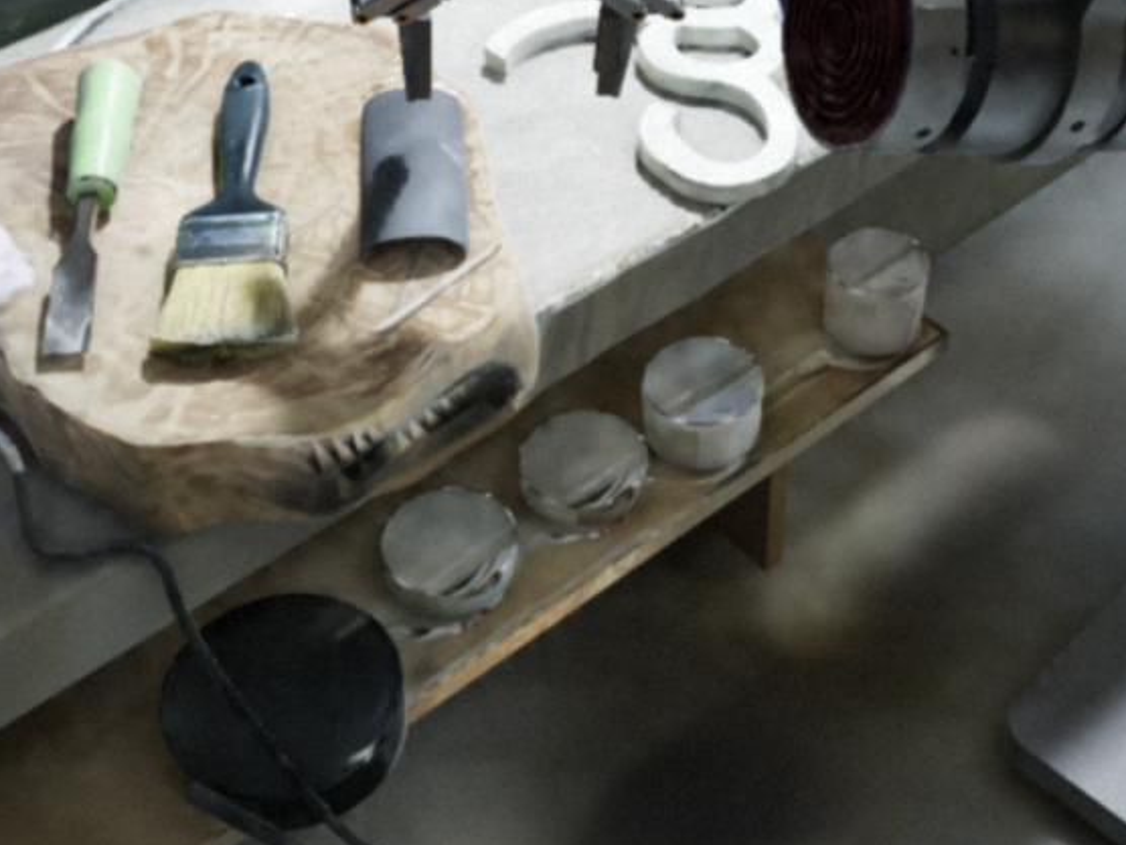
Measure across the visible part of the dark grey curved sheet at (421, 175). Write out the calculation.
Real size ≈ 5.2 cm
Opposite edges: (360, 175), (465, 175)
Size in the image = 465 − 360 = 105 px
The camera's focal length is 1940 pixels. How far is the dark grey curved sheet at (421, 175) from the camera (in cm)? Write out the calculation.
Depth = focal length × real size ÷ size in the image = 1940 × 5.2 ÷ 105 = 96.1 cm
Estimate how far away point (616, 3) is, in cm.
90.8
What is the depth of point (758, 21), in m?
1.176
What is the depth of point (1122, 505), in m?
1.631
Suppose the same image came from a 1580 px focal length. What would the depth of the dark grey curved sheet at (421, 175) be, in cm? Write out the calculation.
Depth = focal length × real size ÷ size in the image = 1580 × 5.2 ÷ 105 = 78.2 cm
